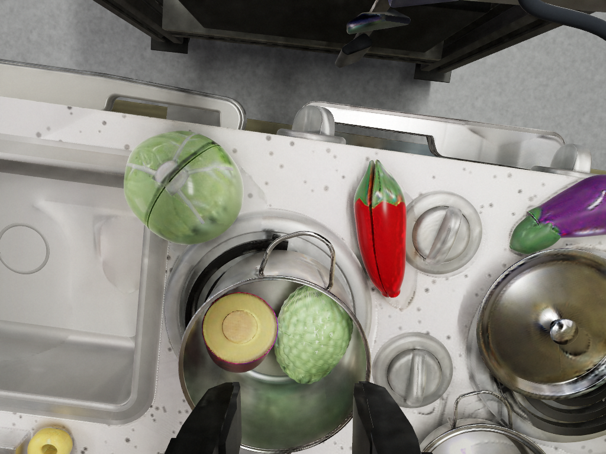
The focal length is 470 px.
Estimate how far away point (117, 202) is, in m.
0.359
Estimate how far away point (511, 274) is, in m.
0.282
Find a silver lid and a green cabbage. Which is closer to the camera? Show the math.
Silver lid: pixel (553, 314), depth ~ 28.6 cm
Green cabbage: pixel (197, 193), depth ~ 23.4 cm
Depths: 23.4 < 28.6
Closer to the camera: green cabbage
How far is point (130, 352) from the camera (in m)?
0.376
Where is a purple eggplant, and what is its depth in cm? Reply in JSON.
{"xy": [573, 216], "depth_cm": 28.3}
